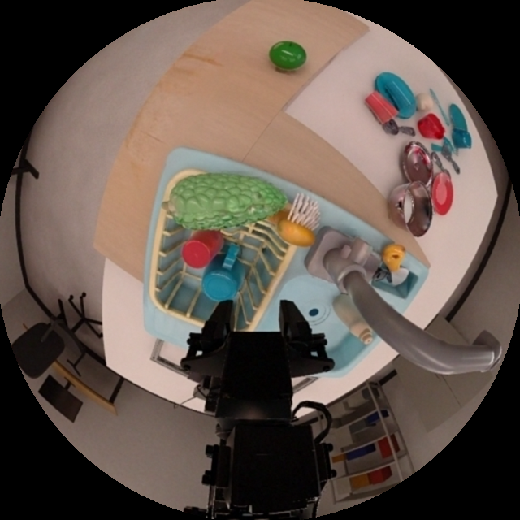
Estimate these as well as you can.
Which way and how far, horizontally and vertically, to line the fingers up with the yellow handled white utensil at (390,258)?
Roughly 5.9 inches right and 1.6 inches up.
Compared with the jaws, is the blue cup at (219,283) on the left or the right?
Left, no doubt.
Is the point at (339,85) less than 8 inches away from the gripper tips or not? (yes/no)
No.
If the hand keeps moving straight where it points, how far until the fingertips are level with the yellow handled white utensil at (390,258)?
About 1.2 inches.
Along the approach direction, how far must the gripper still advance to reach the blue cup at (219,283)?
Estimated 2.2 inches.
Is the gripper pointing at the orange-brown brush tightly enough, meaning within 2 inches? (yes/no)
No.
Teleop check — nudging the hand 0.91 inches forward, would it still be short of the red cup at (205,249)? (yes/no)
Yes.
